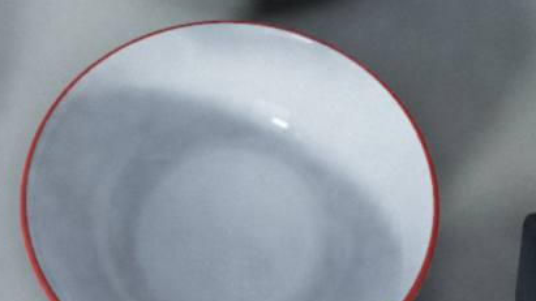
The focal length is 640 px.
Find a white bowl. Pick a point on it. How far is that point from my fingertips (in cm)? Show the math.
Where the fingertips would meet: at (179, 258), depth: about 9.3 cm
White bowl: at (303, 232), depth: about 15.6 cm
Ahead = object depth - fingertip depth = 15.6 - 9.3 = 6.3 cm
Right of the fingertips: about 2.7 cm
Down from the fingertips: about 0.5 cm
Distance = sqrt(ahead^2 + right^2 + down^2) = sqrt(6.3^2 + 2.7^2 + 0.5^2) = 6.9 cm
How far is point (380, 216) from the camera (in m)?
0.15
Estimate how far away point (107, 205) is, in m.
0.16
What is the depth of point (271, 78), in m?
0.16
